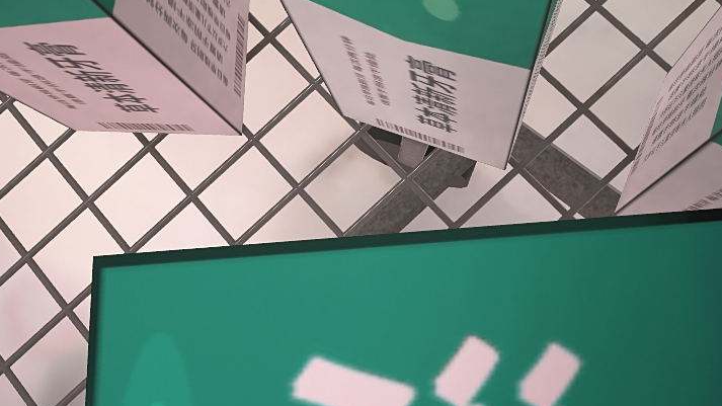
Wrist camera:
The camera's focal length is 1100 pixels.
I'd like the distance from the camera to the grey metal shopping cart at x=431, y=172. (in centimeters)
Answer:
66.9
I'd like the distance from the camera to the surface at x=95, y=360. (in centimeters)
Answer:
7.5
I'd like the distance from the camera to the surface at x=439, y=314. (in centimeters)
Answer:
7.5
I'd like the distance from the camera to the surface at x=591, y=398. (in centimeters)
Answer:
7.3
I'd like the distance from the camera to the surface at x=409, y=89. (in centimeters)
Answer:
26.4
